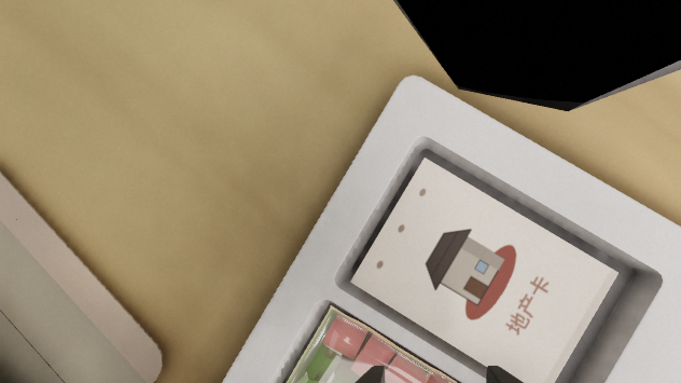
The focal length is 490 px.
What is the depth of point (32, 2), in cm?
16.7
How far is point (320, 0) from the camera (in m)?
0.162
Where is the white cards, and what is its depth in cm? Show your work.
Location: (436, 279)
Endpoints: (387, 221), (581, 336)
Apparent size = sqrt((581 - 387)^2 + (336 - 221)^2) = 226 px
Actual size ≈ 6.5 cm
Distance = focal length * actual size / apparent size = 490 * 6.5 / 226 = 14.1 cm
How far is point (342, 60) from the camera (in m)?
0.161
